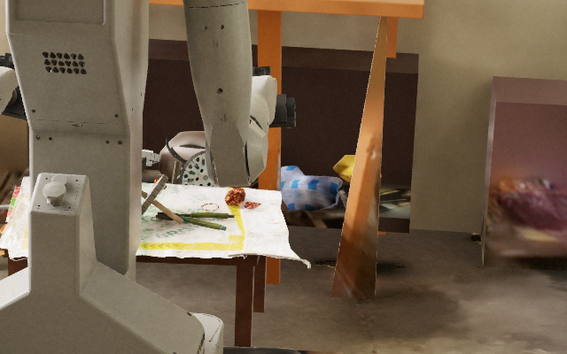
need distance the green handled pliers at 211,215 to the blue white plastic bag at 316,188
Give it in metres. I'd say 0.49 metres.
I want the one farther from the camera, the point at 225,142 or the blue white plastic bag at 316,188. The blue white plastic bag at 316,188.
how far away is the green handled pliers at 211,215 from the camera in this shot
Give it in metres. Approximately 3.87 metres.
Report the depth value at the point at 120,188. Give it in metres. Somewhere near 3.14 metres.
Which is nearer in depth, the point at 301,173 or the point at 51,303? Looks like the point at 51,303.
